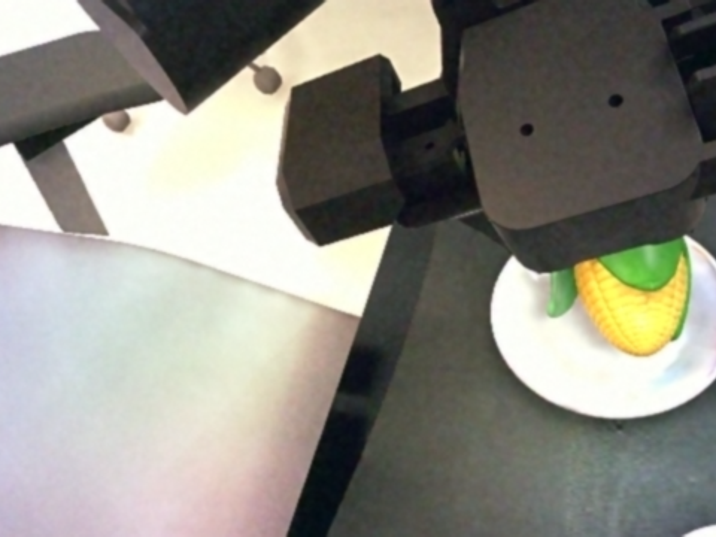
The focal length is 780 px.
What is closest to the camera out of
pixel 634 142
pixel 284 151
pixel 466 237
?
pixel 634 142

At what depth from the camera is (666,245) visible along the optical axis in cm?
27.0

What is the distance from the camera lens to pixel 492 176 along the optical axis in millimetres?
178

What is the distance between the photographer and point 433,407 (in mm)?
328

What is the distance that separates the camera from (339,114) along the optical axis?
0.819 feet

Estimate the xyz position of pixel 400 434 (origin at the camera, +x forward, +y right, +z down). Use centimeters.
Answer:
(32.4, 1.8, 6.9)

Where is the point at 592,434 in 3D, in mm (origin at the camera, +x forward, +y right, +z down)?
(306, 92, 65)

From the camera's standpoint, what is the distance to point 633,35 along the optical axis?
0.575 ft

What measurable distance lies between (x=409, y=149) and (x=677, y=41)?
0.096 metres

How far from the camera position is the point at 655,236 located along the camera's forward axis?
0.184 meters

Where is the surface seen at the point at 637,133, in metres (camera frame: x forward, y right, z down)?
(0.168, 0.060, -0.029)

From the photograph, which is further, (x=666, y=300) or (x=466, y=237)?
(x=466, y=237)

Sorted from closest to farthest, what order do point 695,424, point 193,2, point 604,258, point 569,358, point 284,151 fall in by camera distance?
point 193,2 → point 284,151 → point 604,258 → point 695,424 → point 569,358

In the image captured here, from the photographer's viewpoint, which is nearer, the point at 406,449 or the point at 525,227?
the point at 525,227

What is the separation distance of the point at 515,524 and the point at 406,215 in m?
0.127

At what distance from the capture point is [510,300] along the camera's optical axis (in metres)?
0.340

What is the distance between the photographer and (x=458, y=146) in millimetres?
251

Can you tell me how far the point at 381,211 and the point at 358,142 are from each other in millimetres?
23

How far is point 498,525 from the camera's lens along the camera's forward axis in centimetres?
29.5

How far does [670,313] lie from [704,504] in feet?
0.239

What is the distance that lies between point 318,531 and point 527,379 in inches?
4.05

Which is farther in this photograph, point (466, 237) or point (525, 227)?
point (466, 237)

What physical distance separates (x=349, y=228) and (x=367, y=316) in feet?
0.386
